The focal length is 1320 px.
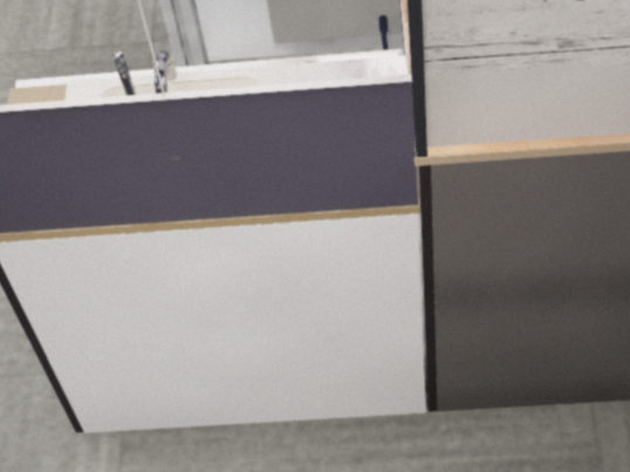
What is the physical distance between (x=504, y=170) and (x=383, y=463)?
0.518 metres

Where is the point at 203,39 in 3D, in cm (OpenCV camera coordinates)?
(-15.2, -26.7, 179.4)

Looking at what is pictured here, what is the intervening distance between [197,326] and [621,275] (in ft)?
1.585

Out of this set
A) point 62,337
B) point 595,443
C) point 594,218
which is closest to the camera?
point 594,218

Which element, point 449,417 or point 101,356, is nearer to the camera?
point 101,356

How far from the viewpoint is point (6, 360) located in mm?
1811

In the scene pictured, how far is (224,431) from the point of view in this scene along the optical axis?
1.717 m

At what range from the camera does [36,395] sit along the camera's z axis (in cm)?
177.4

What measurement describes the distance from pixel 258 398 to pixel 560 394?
0.384m

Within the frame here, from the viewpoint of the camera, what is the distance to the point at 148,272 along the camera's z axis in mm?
1435

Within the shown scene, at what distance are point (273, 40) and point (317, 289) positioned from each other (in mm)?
505

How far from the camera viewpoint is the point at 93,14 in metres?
2.194

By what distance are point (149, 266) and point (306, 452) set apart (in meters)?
0.397

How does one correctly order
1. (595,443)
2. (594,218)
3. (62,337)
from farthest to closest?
(595,443), (62,337), (594,218)

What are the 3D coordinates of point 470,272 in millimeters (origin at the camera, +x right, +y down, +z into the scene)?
(170, 40, 1449)

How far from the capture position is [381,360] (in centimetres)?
159.7

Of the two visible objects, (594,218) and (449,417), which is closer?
(594,218)

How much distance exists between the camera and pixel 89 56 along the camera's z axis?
2.138 metres

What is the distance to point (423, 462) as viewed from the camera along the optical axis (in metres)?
1.667

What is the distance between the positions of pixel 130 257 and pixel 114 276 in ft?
0.142

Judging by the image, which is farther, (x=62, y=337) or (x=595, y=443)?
(x=595, y=443)

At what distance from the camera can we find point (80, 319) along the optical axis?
1.509 meters

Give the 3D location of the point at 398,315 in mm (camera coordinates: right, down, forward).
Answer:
(96, 92, 1516)
